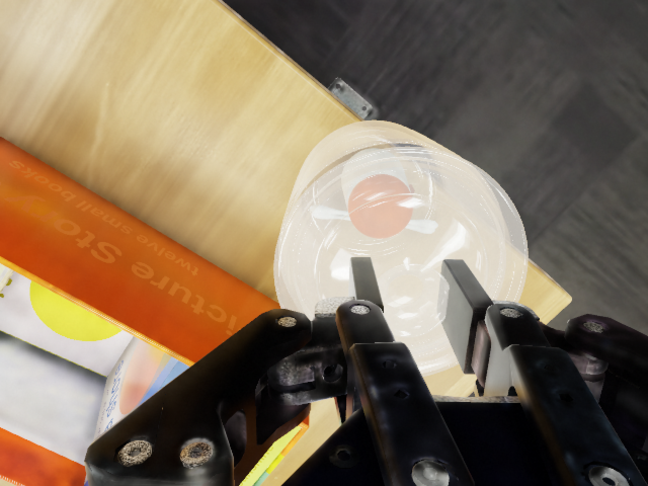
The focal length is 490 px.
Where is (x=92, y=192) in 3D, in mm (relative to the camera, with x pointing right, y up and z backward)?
(-131, 28, -276)

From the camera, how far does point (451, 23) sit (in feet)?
3.044

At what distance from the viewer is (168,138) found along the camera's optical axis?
0.882 feet

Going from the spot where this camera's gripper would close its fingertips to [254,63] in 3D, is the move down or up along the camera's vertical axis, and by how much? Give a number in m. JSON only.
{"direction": "up", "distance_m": 0.108}

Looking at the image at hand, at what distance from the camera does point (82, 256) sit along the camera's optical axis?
223mm

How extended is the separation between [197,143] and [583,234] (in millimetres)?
1037

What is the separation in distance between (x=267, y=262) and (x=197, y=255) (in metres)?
0.042

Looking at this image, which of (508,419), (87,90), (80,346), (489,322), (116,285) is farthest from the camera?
(80,346)

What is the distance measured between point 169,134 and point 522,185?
92.7cm

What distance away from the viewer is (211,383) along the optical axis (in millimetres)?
95

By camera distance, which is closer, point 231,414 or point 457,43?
point 231,414

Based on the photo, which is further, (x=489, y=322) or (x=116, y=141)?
(x=116, y=141)

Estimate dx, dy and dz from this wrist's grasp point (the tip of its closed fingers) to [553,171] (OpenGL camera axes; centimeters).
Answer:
(45.5, 16.5, -86.0)

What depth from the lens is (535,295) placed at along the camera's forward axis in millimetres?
305

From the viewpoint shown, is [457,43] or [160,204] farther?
[457,43]

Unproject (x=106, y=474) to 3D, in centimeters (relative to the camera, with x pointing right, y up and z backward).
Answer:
(-3.3, -3.5, -7.4)

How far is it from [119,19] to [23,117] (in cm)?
7.6

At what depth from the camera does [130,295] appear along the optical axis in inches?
8.71

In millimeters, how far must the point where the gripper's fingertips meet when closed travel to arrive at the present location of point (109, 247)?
153

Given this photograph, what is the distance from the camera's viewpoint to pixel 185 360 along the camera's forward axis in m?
0.209

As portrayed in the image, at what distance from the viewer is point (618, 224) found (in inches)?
42.30

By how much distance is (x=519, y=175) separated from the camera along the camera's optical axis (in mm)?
1033

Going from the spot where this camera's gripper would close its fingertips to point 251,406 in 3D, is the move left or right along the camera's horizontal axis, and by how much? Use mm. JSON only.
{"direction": "left", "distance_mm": 43}

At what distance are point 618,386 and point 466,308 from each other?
4.1cm

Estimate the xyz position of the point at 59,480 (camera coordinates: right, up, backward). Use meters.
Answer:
(-0.132, -0.118, -0.244)

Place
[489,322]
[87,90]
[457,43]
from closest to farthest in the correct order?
[489,322] → [87,90] → [457,43]
